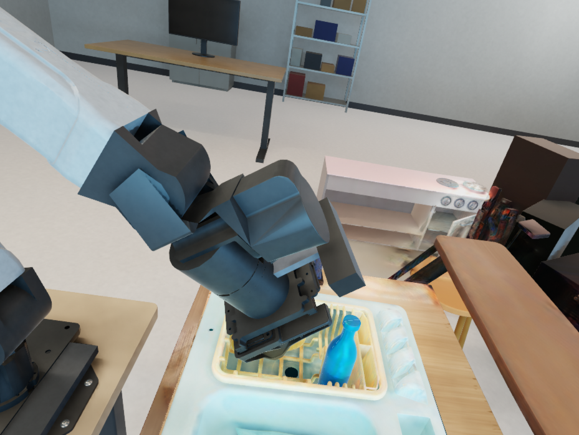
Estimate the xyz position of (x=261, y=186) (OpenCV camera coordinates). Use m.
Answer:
(-0.019, -0.022, 0.254)

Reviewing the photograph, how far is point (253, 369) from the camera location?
0.435 m

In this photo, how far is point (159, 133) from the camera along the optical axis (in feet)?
0.882

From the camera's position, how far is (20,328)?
35.0 centimetres

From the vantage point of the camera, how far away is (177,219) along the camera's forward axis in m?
0.248

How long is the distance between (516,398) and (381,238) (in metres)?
1.977

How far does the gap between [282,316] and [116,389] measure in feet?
0.873

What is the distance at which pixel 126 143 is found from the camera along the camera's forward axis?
0.231 metres

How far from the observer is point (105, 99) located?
247mm

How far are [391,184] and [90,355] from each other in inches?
72.51

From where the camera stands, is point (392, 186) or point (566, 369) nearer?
point (566, 369)

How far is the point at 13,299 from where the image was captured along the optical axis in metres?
0.352

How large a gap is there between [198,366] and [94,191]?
0.208 m

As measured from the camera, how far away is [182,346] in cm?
50.1

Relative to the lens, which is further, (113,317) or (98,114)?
(113,317)

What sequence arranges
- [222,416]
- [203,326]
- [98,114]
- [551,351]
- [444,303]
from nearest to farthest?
[98,114]
[222,416]
[203,326]
[551,351]
[444,303]

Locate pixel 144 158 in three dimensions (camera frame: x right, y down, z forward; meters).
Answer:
(-0.093, -0.038, 0.235)
